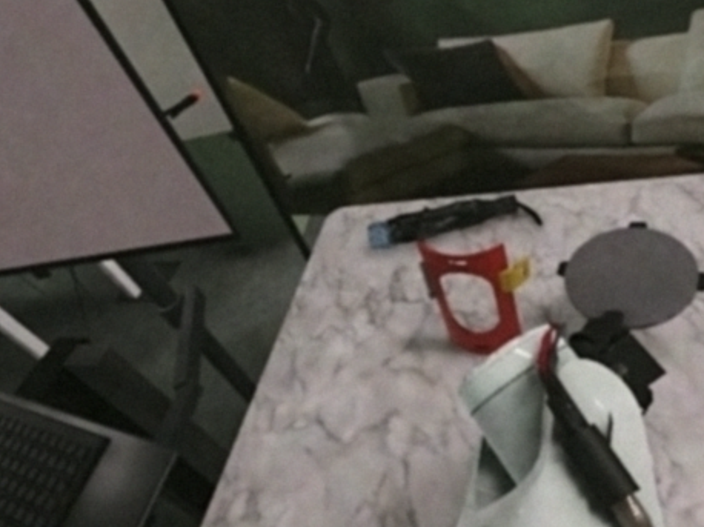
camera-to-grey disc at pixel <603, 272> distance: 52.1 centimetres
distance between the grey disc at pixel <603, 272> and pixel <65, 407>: 95.8 centimetres
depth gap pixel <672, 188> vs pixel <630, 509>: 49.6 centimetres
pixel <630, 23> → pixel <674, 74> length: 12.9 centimetres
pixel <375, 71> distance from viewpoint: 104.3 centimetres
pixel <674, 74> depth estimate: 80.7 centimetres
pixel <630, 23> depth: 77.0 centimetres
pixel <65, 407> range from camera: 98.4 centimetres
